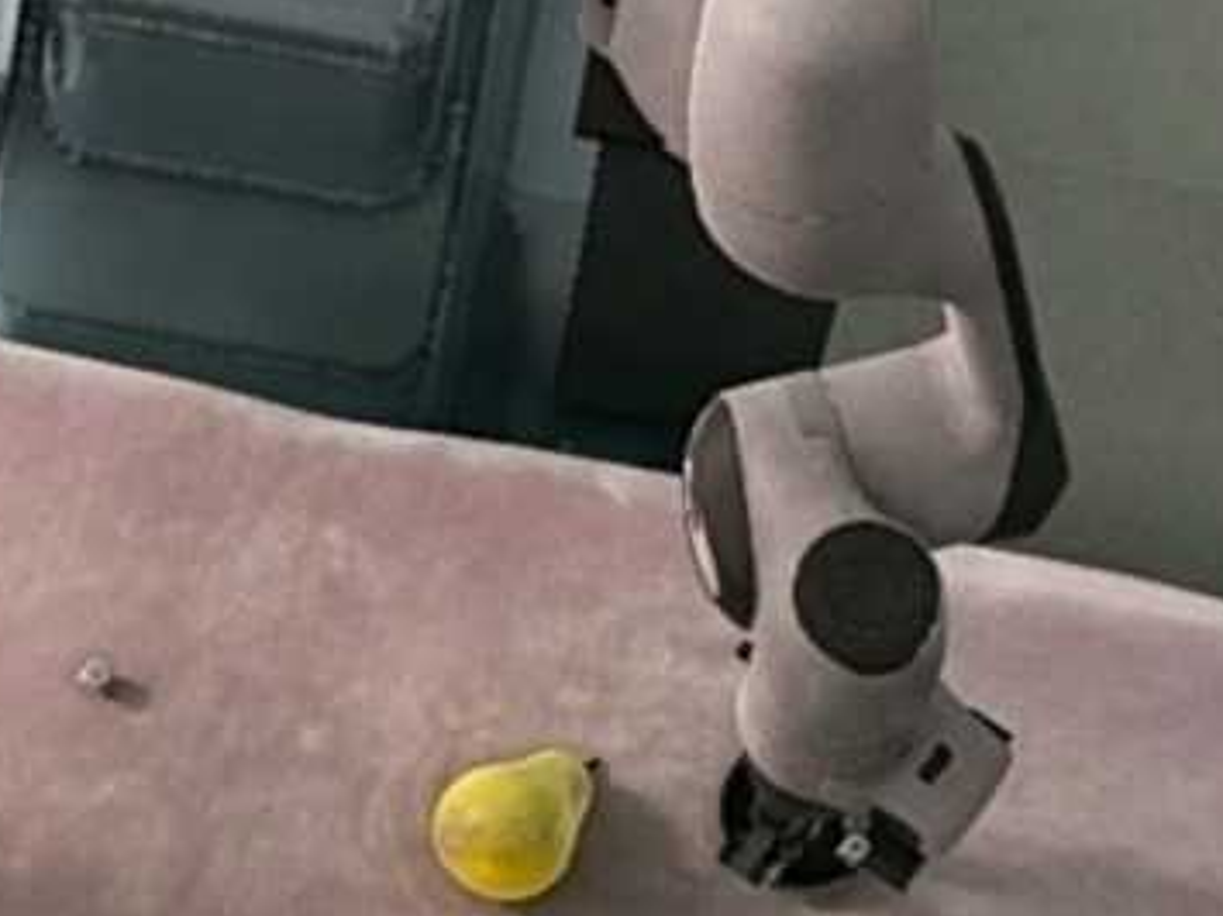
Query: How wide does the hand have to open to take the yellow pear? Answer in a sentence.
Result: My estimate is 7 centimetres.
